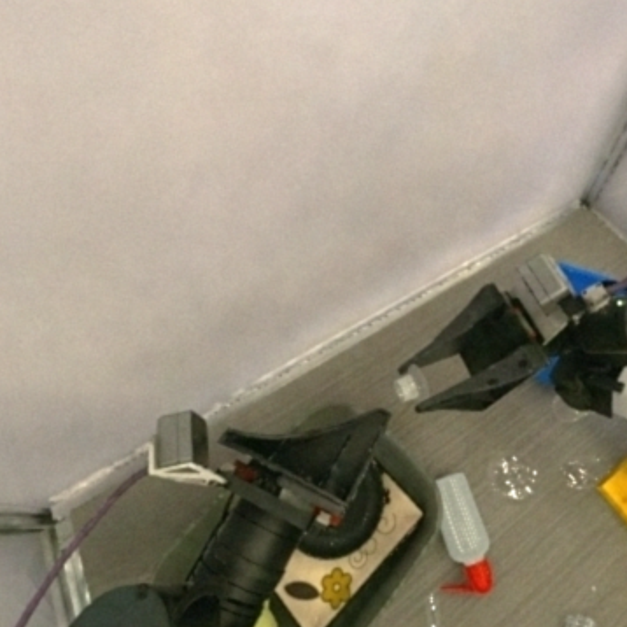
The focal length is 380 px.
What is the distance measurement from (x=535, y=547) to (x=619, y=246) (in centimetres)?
61.6

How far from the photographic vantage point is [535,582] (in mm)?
439

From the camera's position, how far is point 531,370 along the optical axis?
0.272 meters

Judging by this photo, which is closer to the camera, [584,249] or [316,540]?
[316,540]

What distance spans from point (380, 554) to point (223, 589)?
339 mm

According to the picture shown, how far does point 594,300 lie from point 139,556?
2.255ft

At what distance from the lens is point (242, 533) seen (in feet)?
0.916

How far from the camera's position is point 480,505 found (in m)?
0.506

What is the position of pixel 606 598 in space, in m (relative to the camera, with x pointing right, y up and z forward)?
(0.403, -0.392, 0.403)

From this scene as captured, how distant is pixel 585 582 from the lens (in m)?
0.419

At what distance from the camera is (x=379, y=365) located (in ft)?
2.176

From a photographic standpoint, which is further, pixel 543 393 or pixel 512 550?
pixel 543 393

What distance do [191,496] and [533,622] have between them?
0.527 m

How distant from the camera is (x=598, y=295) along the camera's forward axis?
234 millimetres

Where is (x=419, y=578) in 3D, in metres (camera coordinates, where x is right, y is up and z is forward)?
(0.157, -0.375, 0.487)

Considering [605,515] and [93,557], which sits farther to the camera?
[93,557]

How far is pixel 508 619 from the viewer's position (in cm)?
43.1

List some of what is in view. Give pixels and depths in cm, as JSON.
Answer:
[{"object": "small clear glass bottle", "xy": [592, 468], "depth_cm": 46.1}, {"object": "white wash bottle", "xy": [468, 535], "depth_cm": 44.7}]
